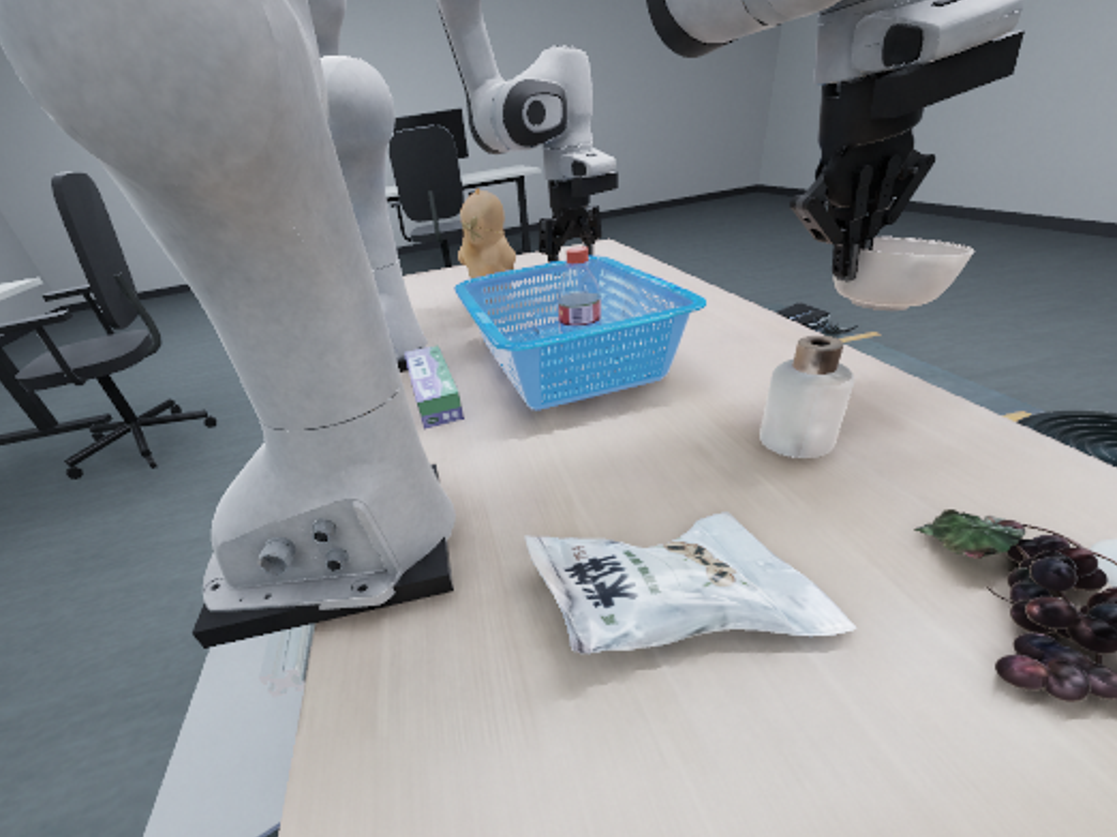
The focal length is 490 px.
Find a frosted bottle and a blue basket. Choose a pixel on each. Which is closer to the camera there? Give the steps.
Frosted bottle: at (812, 433), depth ≈ 47.4 cm
Blue basket: at (523, 358), depth ≈ 57.8 cm
Depths: 47.4 < 57.8
Closer: frosted bottle
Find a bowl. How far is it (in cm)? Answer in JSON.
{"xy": [934, 264], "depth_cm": 45.8}
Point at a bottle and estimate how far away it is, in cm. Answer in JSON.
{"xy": [576, 279], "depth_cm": 63.1}
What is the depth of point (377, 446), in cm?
36.2
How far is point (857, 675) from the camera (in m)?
0.310
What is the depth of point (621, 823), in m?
0.262
